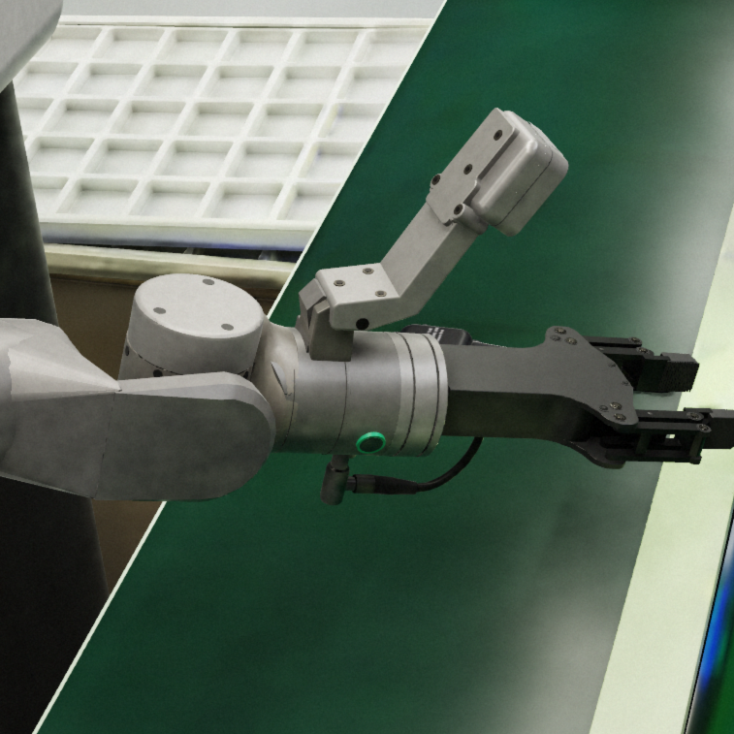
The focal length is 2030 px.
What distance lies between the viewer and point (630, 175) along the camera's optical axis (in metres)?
1.30

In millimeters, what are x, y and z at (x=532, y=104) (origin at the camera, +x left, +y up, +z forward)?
(-113, 179, 1385)

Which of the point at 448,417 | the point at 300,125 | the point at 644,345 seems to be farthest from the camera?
the point at 300,125

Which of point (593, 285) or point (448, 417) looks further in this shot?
point (593, 285)

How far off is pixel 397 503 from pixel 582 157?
1.204 ft

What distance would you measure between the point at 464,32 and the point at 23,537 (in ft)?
1.78

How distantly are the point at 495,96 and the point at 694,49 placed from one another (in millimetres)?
152

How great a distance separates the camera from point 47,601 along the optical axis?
3.888 feet

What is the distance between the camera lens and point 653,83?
4.584 ft

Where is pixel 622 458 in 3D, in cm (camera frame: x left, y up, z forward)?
(-11.8, -4.2, 93.6)

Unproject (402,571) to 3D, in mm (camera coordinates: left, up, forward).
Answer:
(-18, -101, 1002)

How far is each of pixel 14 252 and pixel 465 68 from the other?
47.2 cm

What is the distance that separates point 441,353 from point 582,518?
5.98 inches

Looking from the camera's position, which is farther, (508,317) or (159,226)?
(159,226)

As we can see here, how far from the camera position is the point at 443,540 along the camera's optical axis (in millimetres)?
1019

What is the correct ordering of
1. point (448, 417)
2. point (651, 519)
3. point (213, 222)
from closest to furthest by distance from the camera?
1. point (448, 417)
2. point (651, 519)
3. point (213, 222)

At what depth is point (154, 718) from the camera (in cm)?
93.1

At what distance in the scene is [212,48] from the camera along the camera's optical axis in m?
1.74

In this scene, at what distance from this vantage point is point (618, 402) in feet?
3.09

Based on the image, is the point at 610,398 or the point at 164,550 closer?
the point at 610,398

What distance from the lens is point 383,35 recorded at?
1.71 meters

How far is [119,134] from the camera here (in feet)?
5.29

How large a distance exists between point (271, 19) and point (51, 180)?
281mm
